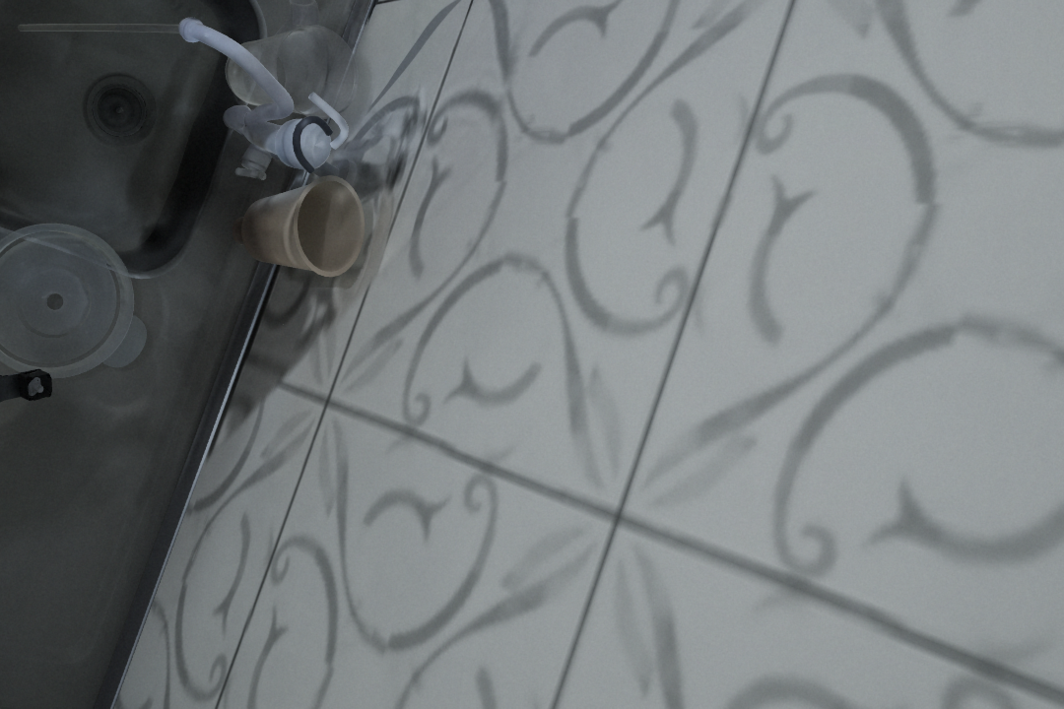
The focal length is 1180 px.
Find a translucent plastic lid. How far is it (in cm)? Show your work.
Location: (90, 307)
Edges: (32, 225), (73, 375)
Apparent span = √((73 − 32)² + (375 − 225)²) = 156 px
Actual span ≈ 19.4 cm
Depth = focal length × actual span / apparent span = 1180 × 19.4 / 156 = 146.7 cm
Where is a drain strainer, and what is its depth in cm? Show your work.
Location: (110, 106)
Edges: (92, 110), (145, 110)
Apparent span = 145 − 92 = 53 px
Actual span ≈ 7.0 cm
Depth = focal length × actual span / apparent span = 1180 × 7.0 / 53 = 155.8 cm
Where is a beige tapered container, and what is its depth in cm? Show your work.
Location: (278, 232)
Edges: (250, 254), (363, 214)
Apparent span = √((363 − 250)² + (254 − 214)²) = 120 px
Actual span ≈ 14.0 cm
Depth = focal length × actual span / apparent span = 1180 × 14.0 / 120 = 137.7 cm
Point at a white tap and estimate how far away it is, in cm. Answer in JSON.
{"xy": [310, 146], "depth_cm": 129.2}
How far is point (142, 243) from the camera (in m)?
1.638
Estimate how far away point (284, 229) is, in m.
1.329
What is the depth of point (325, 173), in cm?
150.7
